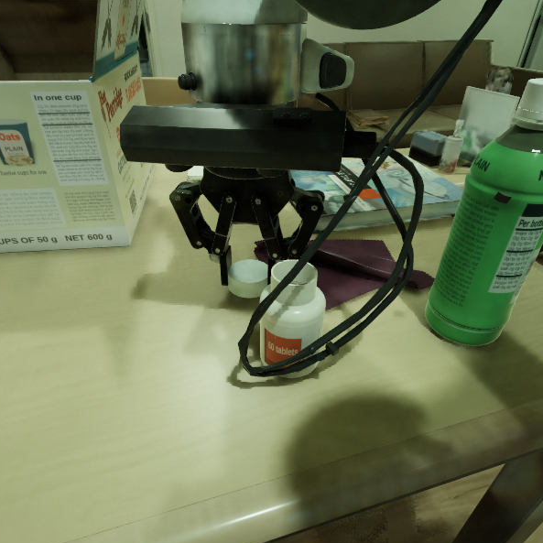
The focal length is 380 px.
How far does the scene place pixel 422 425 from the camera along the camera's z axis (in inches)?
10.96

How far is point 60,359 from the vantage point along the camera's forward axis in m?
0.325

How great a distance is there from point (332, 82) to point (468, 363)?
0.256 m

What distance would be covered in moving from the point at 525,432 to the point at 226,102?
0.315 m

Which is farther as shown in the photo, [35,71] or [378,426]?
[35,71]

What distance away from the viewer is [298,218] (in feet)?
1.813

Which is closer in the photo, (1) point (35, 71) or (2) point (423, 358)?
(2) point (423, 358)

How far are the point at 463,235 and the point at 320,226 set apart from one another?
9.12 inches

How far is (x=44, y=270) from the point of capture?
1.431 feet

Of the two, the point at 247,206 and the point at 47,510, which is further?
the point at 247,206

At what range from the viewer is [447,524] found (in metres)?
0.919

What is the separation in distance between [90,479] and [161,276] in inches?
8.88

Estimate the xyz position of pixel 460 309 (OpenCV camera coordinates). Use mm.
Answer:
(158, 32, 326)

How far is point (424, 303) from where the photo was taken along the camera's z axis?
1.296 ft

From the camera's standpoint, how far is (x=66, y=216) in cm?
44.7

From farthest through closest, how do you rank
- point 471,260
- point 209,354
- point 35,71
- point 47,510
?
point 35,71, point 209,354, point 471,260, point 47,510

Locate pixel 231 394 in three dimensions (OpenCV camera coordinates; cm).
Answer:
(-3.2, 9.6, 29.8)

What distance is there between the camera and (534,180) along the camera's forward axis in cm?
25.8

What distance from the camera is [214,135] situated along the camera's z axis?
8.81 inches

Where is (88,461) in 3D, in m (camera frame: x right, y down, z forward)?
(-0.122, 0.126, 0.251)

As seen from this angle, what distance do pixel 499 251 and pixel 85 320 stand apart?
36.2cm

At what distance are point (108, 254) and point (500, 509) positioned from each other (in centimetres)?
59.8

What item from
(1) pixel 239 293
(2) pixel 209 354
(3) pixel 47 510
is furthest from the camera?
(1) pixel 239 293
